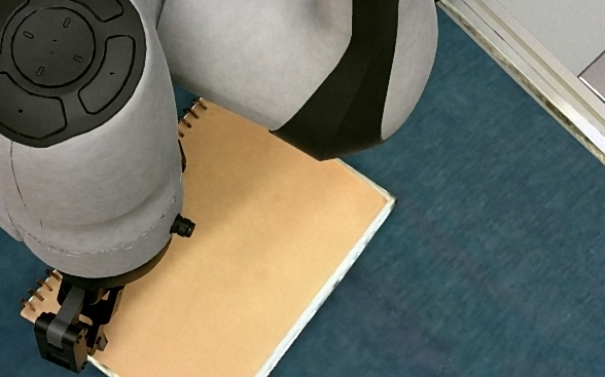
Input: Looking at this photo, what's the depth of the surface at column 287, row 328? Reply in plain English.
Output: Depth: 761 mm.
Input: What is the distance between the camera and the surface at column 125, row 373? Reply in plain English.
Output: Depth: 744 mm.
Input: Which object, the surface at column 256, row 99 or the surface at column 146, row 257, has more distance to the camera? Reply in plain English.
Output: Farther: the surface at column 146, row 257
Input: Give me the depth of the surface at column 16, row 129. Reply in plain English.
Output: Approximately 445 mm.
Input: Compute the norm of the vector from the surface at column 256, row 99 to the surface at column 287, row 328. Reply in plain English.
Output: The distance is about 280 mm.
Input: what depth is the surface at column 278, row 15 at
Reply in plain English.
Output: Somewhere near 494 mm.
